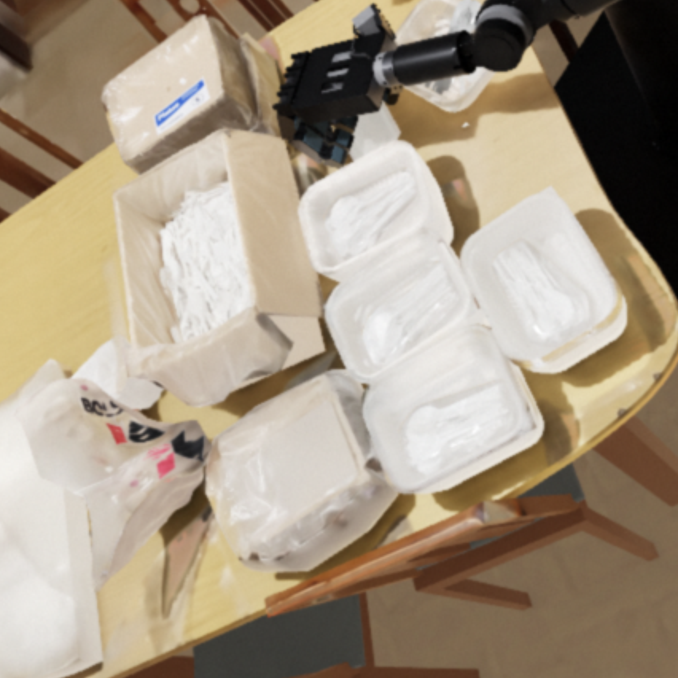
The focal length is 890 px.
* **distance from camera to the large cardboard box at [222, 368]:** 114.3 cm
* **distance camera to pixel [645, 15]:** 115.7 cm
* **camera-to-pixel [319, 513] distance:** 105.7 cm
* **farther from lens, pixel [330, 611] or pixel [500, 349]:** pixel [330, 611]
